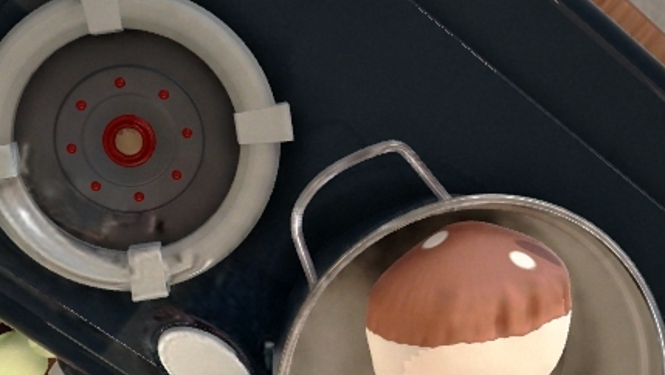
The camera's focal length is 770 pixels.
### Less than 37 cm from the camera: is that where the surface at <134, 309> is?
yes

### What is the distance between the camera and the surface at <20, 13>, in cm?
19.4

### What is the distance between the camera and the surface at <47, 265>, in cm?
19.8

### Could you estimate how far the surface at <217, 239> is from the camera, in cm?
20.2

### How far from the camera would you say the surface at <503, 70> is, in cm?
21.9

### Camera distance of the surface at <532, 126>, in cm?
21.9

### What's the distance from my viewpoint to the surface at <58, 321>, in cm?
21.0

